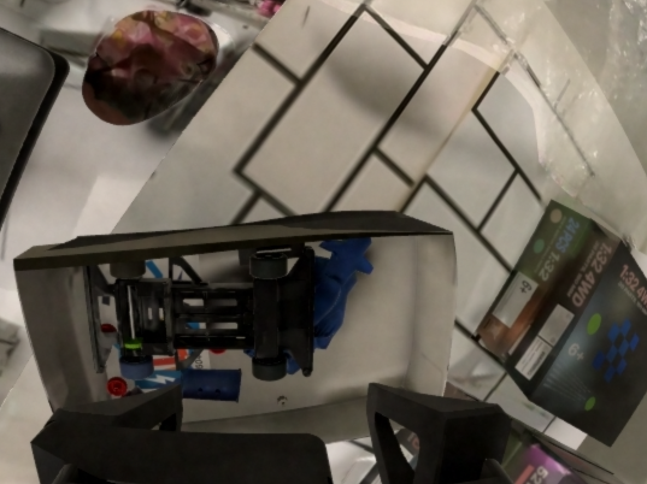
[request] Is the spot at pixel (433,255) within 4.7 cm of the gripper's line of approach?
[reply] No.
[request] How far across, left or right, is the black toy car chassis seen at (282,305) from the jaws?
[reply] Right by 0.6 cm.
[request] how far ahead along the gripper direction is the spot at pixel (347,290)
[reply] 11.5 cm.
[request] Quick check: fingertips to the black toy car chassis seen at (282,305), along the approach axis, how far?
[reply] 9.8 cm.
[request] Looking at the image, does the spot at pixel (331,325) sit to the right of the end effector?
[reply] Yes.
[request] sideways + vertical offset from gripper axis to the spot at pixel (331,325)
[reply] Right by 3.9 cm, down by 1.2 cm.
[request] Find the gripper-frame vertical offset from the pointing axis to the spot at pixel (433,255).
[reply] Up by 3.3 cm.
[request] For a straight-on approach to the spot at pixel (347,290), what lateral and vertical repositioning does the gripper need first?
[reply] Right by 4.8 cm, up by 1.1 cm.
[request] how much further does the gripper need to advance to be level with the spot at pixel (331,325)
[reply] 11.3 cm.
